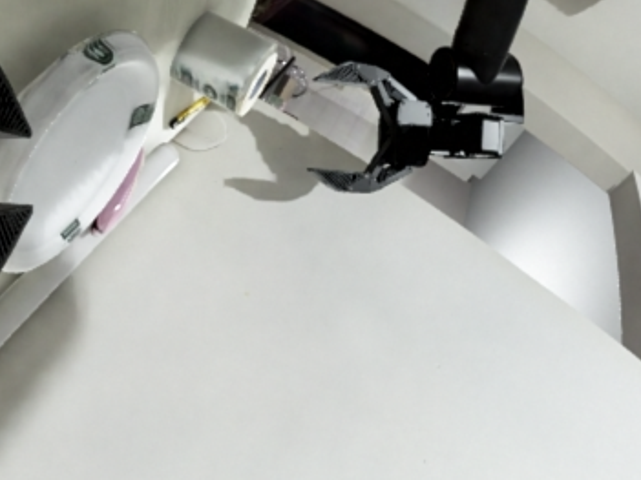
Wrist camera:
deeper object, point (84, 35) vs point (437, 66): Point (437, 66)
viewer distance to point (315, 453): 52.1 centimeters
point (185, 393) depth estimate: 51.4 centimeters
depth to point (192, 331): 55.8 centimeters
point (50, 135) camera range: 27.7 centimeters
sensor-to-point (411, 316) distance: 67.0 centimeters
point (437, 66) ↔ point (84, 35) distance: 48.0 centimeters
